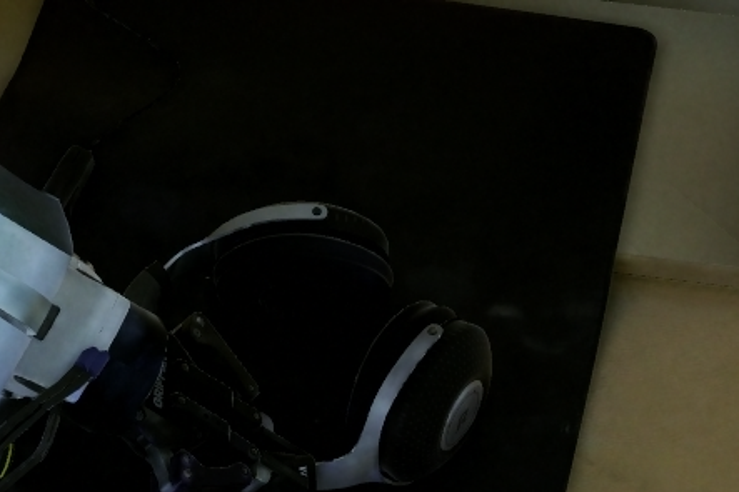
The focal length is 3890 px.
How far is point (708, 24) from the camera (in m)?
2.580
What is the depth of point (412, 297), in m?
2.401
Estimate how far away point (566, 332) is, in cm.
238.2
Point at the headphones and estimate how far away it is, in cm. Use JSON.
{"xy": [319, 246], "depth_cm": 230.1}
